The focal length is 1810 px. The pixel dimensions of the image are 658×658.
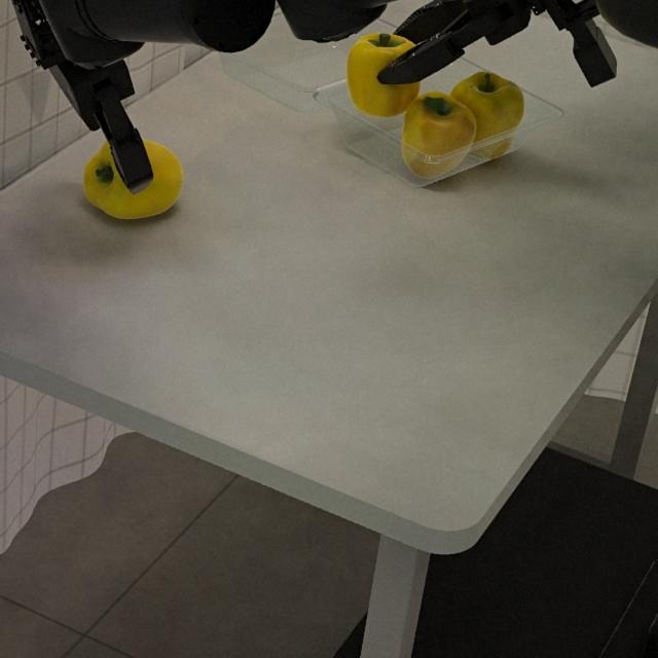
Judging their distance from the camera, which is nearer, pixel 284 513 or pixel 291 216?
pixel 291 216

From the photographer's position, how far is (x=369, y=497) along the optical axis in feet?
4.775

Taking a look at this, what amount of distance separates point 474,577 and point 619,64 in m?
0.648

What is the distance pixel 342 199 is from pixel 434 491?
1.543 feet

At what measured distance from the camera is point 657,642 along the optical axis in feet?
6.195

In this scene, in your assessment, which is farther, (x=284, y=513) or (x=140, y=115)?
(x=284, y=513)

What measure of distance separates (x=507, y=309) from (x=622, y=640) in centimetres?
47.1

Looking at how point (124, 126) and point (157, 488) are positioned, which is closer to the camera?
point (124, 126)

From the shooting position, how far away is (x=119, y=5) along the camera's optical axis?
54.30 inches

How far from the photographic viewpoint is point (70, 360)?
156.5 centimetres

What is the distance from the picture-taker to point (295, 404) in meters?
1.549

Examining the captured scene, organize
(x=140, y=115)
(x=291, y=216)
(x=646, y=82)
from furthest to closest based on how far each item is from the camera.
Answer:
(x=646, y=82), (x=140, y=115), (x=291, y=216)

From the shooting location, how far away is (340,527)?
2576 millimetres

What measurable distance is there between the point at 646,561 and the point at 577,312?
1.732 ft

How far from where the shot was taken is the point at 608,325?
1.711 meters

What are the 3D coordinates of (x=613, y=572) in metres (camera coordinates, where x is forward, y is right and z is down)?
(2.120, 0.332, 0.284)

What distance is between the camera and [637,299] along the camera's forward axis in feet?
5.760

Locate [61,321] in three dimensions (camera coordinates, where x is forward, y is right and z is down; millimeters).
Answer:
(1613, -238, -7)

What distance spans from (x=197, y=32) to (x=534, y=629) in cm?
95.2

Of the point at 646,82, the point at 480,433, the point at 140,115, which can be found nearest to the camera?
the point at 480,433

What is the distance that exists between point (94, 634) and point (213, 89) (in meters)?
0.753

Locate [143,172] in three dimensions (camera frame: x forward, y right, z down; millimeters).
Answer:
(1671, -171, -144)

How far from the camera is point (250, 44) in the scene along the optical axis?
1348 millimetres
